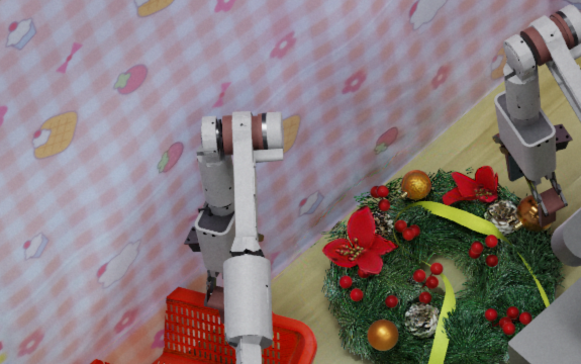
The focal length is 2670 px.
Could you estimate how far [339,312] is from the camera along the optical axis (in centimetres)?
338.2

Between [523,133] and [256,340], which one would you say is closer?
[256,340]

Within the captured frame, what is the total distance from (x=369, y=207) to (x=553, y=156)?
12.40 inches

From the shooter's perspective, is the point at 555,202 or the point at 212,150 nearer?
the point at 212,150

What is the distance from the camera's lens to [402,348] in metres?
3.342

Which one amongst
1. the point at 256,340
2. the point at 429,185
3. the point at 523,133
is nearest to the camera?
the point at 256,340

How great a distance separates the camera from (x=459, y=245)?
3.442 meters

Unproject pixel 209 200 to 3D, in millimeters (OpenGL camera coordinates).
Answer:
(-95, -22, -3134)

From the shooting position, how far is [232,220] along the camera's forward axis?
3.149 m

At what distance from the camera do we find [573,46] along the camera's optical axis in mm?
3087

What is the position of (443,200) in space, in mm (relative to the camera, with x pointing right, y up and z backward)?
(195, -24, -3421)

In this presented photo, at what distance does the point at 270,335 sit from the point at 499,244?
0.530 m

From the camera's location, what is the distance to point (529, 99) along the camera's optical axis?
123.25 inches

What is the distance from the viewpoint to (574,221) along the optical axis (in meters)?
2.473

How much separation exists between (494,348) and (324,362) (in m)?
0.220

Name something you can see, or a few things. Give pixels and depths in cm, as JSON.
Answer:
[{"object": "small gold ball ornament", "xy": [380, 330], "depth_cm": 331.8}]

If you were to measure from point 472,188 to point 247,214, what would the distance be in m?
0.503

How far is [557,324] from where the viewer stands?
102.58 inches
